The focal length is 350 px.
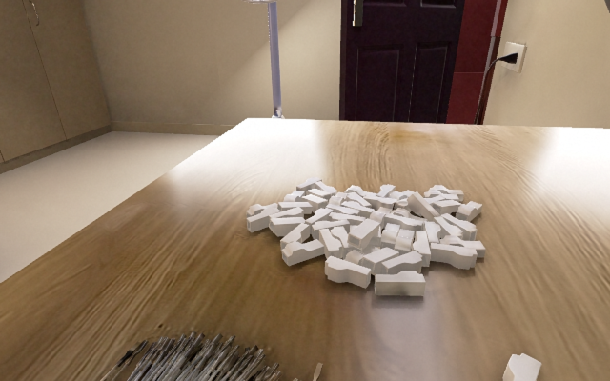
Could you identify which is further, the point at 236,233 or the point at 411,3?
the point at 411,3

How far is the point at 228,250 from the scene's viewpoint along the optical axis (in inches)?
9.45

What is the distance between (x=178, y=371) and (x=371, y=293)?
105mm

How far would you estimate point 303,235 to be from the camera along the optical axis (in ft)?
0.80

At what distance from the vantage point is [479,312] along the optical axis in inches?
7.21

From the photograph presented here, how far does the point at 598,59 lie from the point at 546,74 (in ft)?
0.67

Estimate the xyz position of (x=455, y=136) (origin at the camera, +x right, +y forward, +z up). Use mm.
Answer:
(205, 475, 73)

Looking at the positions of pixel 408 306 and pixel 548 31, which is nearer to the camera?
pixel 408 306

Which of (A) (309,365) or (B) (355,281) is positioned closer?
(A) (309,365)

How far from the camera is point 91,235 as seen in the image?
0.26 metres

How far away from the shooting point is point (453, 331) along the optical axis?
0.564ft

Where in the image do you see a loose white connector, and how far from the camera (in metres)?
(436,229), 0.240 metres

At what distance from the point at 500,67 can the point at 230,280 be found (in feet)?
4.19

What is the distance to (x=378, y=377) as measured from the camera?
150 mm

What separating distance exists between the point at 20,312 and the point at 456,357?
0.741 feet

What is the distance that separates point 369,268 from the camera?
0.21 meters

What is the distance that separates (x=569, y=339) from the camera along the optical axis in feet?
0.55

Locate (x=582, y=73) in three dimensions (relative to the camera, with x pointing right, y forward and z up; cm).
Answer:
(55.0, 69.0, 23.1)
